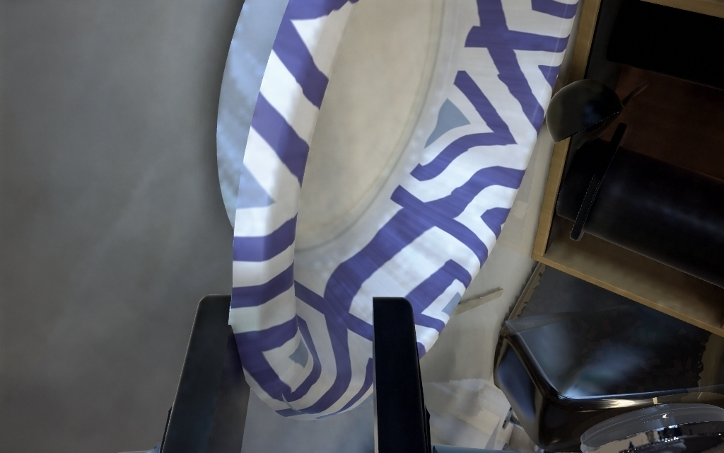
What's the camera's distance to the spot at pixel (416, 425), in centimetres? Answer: 8.4 cm.
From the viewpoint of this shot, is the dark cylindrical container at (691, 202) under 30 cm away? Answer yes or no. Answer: No.
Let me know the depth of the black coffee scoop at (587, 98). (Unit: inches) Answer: 13.1 in.
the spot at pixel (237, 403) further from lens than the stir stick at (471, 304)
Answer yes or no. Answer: No.
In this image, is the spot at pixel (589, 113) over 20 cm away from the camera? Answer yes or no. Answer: Yes.
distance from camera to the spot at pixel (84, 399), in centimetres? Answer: 12.1 cm.
